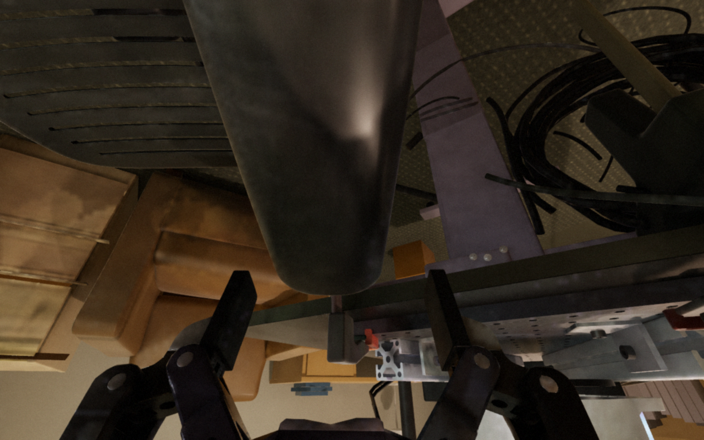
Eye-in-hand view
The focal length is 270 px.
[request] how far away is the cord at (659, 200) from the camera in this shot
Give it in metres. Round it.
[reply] 0.15 m
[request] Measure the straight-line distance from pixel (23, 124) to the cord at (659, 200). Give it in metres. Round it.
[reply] 0.68 m
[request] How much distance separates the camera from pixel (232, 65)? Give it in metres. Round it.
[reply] 0.06 m
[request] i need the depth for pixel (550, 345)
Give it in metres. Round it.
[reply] 0.33 m
